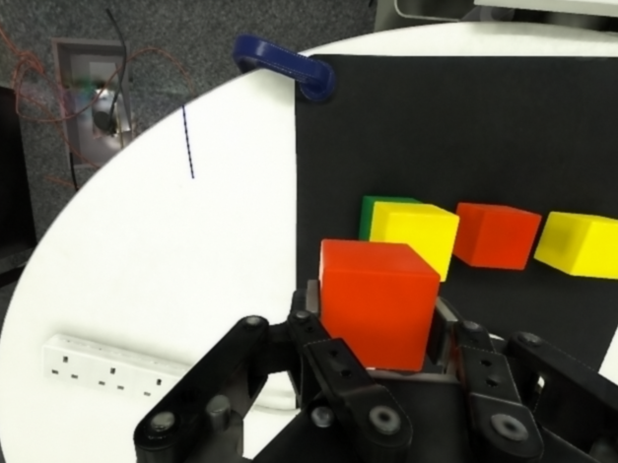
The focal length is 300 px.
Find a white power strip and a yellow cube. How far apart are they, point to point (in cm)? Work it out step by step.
White power strip: at (121, 370), depth ~ 35.6 cm
Yellow cube: at (583, 234), depth ~ 26.5 cm
Gap across the image ~ 48.1 cm
Depth gap = 35.6 - 26.5 = 9.1 cm
Total distance = sqrt(gap across the image**2 + depth gap**2) = sqrt(48.1**2 + 9.1**2) = 49.0 cm
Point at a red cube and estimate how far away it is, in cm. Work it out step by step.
Pixel: (501, 245)
Edges: (493, 267), (499, 205)
Apparent size = sqrt((499 - 493)**2 + (267 - 205)**2) = 62 px
True size ~ 5.9 cm
Depth = focal length * true size / apparent size = 300 * 5.9 / 62 = 28.5 cm
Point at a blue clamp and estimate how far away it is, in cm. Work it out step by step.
Pixel: (318, 87)
Edges: (233, 48), (334, 86)
Apparent size = sqrt((334 - 233)**2 + (86 - 48)**2) = 108 px
True size ~ 8.8 cm
Depth = focal length * true size / apparent size = 300 * 8.8 / 108 = 24.4 cm
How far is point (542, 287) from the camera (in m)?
0.335
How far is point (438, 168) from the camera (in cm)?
29.4
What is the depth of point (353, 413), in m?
0.065
